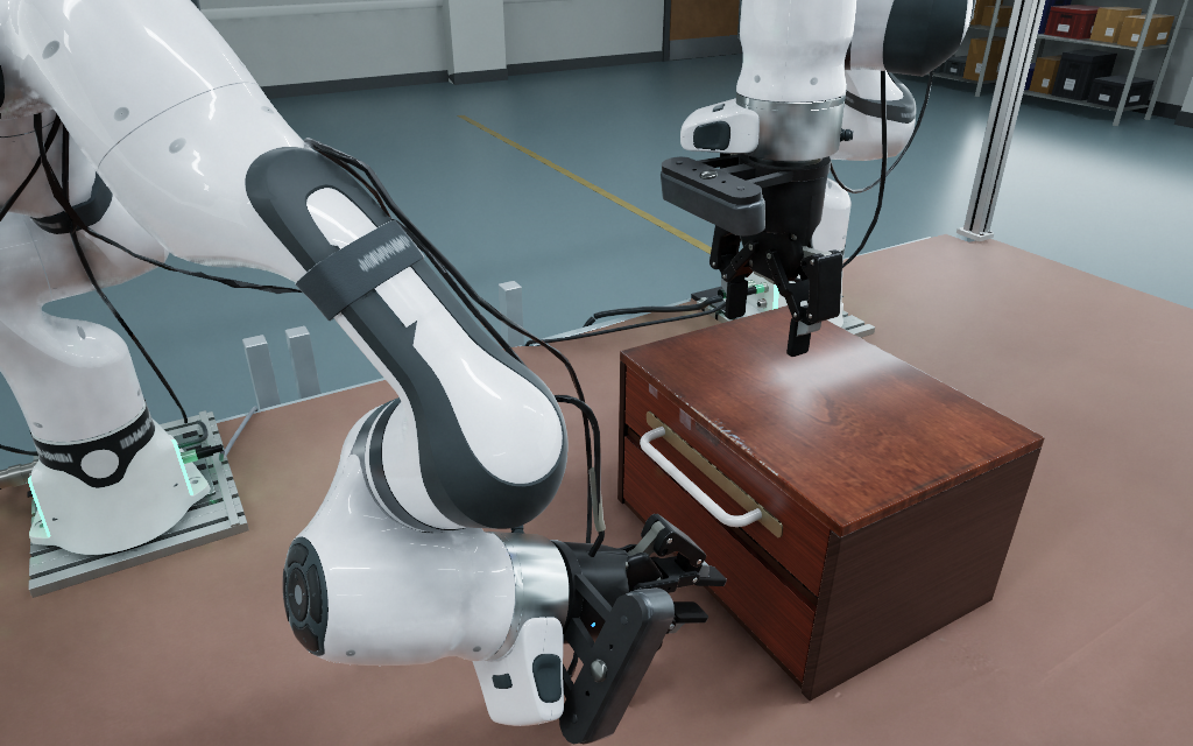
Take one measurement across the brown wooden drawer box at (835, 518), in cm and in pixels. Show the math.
Physical span: about 43.8 cm
Opposite edges: (619, 403), (989, 601)
Span in the image = sqrt((989 - 619)^2 + (601 - 403)^2) = 420 px
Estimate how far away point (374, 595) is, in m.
0.49
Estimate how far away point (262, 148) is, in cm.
47.4
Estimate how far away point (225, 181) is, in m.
0.46
